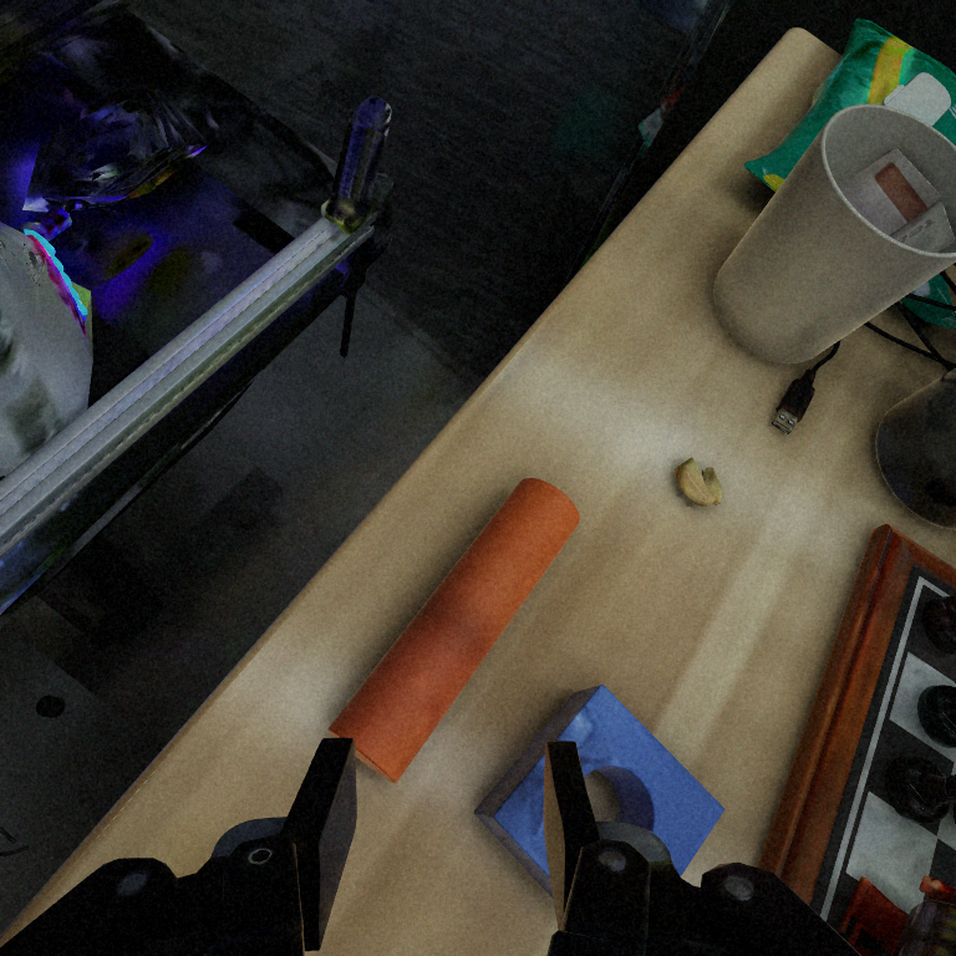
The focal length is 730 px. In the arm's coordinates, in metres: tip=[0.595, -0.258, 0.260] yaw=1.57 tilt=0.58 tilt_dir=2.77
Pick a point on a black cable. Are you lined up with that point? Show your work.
Black cable: at (794, 406)
Where the gripper would land: (371, 774)
Gap right in the image ≈ 0.245 m
Gap up in the image ≈ 0.208 m
Image right, in the arm's axes = (cos(yaw), sin(yaw)) = (cos(1.57), sin(1.57)) = (0.001, 1.000)
Image up, in the arm's axes = (-sin(yaw), cos(yaw)) = (-1.000, 0.001)
Move = gap right * image right + gap up * image up = 0.245 * (0.001, 1.000) + 0.208 * (-1.000, 0.001) = (-0.208, 0.245) m
Target = tip + move = (0.595, -0.258) + (-0.208, 0.245) = (0.387, -0.013) m
Length of the move = sqrt((-0.208)^2 + 0.245^2) = 0.321 m
Lined up (within 0.02 m)? 0.321 >= 0.02, so no
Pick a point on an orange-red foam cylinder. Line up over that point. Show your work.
Orange-red foam cylinder: at (513, 545)
Where the gripper would land: (371, 774)
Gap right in the image ≈ 0.056 m
Gap up in the image ≈ 0.098 m
Image right, in the arm's axes = (cos(yaw), sin(yaw)) = (cos(1.57), sin(1.57)) = (0.001, 1.000)
Image up, in the arm's axes = (-sin(yaw), cos(yaw)) = (-1.000, 0.001)
Move = gap right * image right + gap up * image up = 0.056 * (0.001, 1.000) + 0.098 * (-1.000, 0.001) = (-0.098, 0.056) m
Target = tip + move = (0.595, -0.258) + (-0.098, 0.056) = (0.497, -0.202) m
Length of the move = sqrt((-0.098)^2 + 0.056^2) = 0.113 m
Lined up to begin with (within 0.02 m)? 0.113 >= 0.02, so no
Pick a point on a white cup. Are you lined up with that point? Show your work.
White cup: at (890, 196)
Where the gripper would land: (371, 774)
Gap right in the image ≈ 0.275 m
Gap up in the image ≈ 0.312 m
Image right, in the arm's axes = (cos(yaw), sin(yaw)) = (cos(1.57), sin(1.57)) = (0.001, 1.000)
Image up, in the arm's axes = (-sin(yaw), cos(yaw)) = (-1.000, 0.001)
Move = gap right * image right + gap up * image up = 0.275 * (0.001, 1.000) + 0.312 * (-1.000, 0.001) = (-0.312, 0.275) m
Target = tip + move = (0.595, -0.258) + (-0.312, 0.275) = (0.283, 0.017) m
Length of the move = sqrt((-0.312)^2 + 0.275^2) = 0.416 m
Lined up (within 0.02 m)? 0.416 >= 0.02, so no
